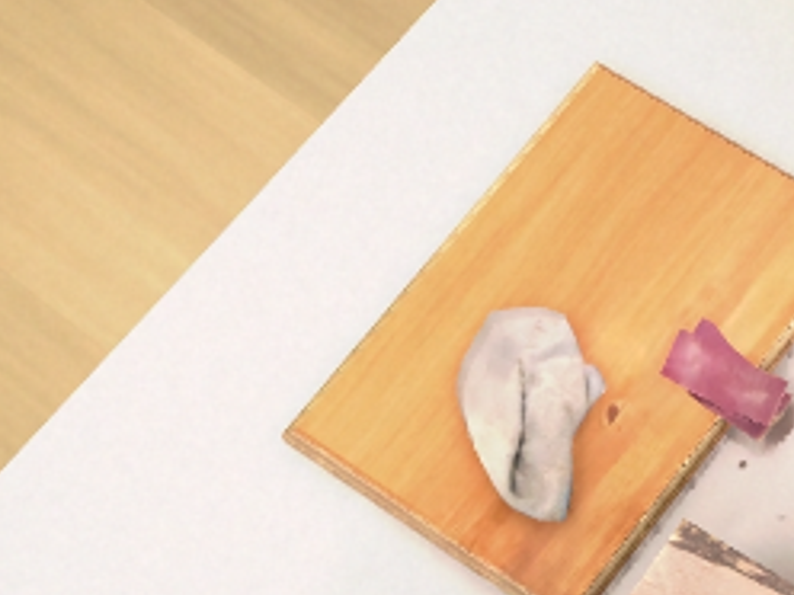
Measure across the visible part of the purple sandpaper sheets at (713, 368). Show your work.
Physical span ≈ 10.7 cm
Edge pixels: (676, 340), (778, 419)
Span in the image = sqrt((778 - 676)^2 + (419 - 340)^2) = 129 px
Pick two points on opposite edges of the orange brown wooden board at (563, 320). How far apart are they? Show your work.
Physical span ≈ 29.0 cm
Edge pixels: (449, 233), (720, 440)
Span in the image = sqrt((720 - 449)^2 + (440 - 233)^2) = 341 px
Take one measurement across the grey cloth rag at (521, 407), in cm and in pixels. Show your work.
Physical span ≈ 10.2 cm
Edge pixels: (457, 388), (578, 425)
Span in the image = sqrt((578 - 457)^2 + (425 - 388)^2) = 127 px
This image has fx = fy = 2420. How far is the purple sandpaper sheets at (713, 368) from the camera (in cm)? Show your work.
Distance = focal length * physical span / span in the image = 2420 * 10.7 / 129 = 200.7 cm
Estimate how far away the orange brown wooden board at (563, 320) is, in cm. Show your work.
Distance = focal length * physical span / span in the image = 2420 * 29.0 / 341 = 205.8 cm
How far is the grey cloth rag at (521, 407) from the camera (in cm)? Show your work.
Distance = focal length * physical span / span in the image = 2420 * 10.2 / 127 = 194.4 cm
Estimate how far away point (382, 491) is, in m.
1.94
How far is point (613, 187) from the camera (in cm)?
204.0
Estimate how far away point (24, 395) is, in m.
2.77
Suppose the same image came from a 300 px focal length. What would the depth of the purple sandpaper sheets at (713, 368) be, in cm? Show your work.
Distance = focal length * physical span / span in the image = 300 * 10.7 / 129 = 24.9 cm
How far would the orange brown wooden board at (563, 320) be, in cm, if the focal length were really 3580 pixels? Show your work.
Distance = focal length * physical span / span in the image = 3580 * 29.0 / 341 = 304.5 cm
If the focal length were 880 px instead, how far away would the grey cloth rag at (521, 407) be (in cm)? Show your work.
Distance = focal length * physical span / span in the image = 880 * 10.2 / 127 = 70.7 cm
